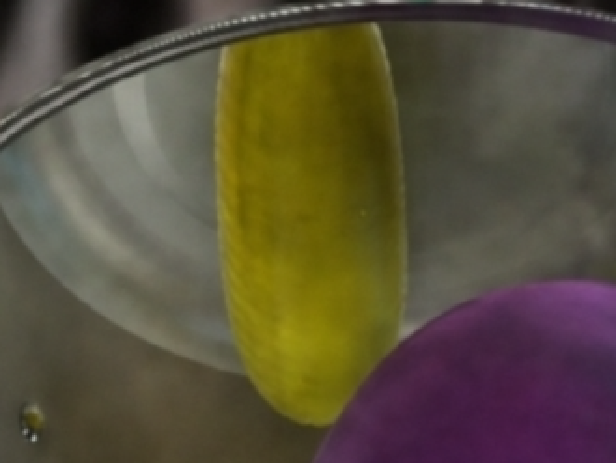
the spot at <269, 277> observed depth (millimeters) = 202
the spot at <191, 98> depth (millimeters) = 216
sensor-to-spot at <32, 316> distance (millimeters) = 221
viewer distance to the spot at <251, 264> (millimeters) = 203
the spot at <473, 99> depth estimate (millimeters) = 217
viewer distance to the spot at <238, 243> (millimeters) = 203
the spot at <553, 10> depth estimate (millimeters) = 128
